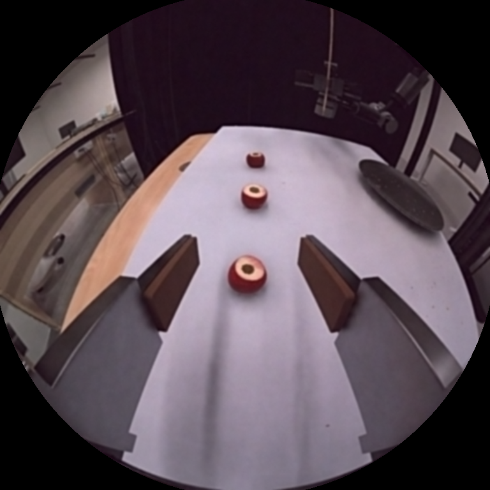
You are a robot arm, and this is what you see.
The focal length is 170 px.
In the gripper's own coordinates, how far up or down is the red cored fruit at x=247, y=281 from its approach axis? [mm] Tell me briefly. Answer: The gripper should go 34 mm down.
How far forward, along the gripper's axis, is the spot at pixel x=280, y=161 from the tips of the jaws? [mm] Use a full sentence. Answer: In the gripper's forward direction, the gap from the tips to the spot at pixel x=280, y=161 measures 237 mm.
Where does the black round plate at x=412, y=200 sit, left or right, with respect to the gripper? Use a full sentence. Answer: Compared with the jaws, the black round plate at x=412, y=200 is off to the right.
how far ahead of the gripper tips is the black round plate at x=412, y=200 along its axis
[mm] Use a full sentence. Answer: For the fingertips to be even with the black round plate at x=412, y=200, the arm must advance 162 mm.
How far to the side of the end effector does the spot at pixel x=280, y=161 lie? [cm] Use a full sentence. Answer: With respect to the gripper tips, the lateral displacement of the spot at pixel x=280, y=161 is 5.7 cm to the right.
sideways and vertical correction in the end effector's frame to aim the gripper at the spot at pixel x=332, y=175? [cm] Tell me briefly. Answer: Go 14.5 cm to the right and 4.9 cm up.
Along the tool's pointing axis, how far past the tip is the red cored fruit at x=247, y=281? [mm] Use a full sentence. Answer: Along where the gripper points, the separation between its tips and the red cored fruit at x=247, y=281 is 24 mm.
